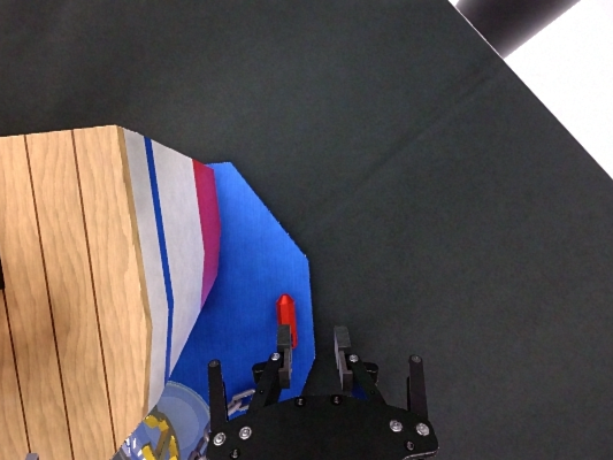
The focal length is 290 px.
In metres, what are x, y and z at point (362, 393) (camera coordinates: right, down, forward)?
(0.027, 0.078, 0.138)

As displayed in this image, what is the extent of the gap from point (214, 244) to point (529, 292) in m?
0.227

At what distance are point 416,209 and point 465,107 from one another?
77 mm

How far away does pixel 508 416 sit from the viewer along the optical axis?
0.219 m

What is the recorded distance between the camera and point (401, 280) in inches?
8.49

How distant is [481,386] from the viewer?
8.60 inches

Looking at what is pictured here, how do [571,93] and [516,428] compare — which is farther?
[571,93]

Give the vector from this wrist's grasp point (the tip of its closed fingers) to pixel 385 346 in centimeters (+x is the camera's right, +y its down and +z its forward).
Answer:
(5.7, 2.1, 4.1)

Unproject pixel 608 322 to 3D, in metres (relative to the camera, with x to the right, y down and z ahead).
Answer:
(0.214, 0.066, 0.208)

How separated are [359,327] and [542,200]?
0.515ft

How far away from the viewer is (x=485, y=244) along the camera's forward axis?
209mm

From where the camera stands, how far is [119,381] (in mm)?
104

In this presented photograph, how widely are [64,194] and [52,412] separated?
83 mm

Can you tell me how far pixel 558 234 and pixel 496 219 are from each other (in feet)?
0.141

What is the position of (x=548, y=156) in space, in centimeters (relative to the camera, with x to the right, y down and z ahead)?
(16.6, -5.0, 20.1)

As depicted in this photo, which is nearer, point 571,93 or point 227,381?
point 227,381

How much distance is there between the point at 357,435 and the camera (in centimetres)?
11.2

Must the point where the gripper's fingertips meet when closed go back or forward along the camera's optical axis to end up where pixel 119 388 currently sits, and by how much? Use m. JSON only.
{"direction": "back", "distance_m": 0.076}

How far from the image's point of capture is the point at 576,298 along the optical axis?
0.208 metres

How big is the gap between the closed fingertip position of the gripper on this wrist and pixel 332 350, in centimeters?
5.4

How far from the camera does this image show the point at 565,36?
0.629 meters

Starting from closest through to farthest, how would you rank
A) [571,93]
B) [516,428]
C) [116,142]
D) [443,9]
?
[116,142] < [443,9] < [516,428] < [571,93]

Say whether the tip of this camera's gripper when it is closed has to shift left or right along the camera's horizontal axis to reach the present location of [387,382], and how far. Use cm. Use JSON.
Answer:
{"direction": "right", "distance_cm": 5.8}

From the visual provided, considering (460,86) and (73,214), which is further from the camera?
(460,86)

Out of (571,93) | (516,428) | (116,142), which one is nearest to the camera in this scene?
(116,142)

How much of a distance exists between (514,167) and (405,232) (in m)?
0.086

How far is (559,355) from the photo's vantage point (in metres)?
0.212
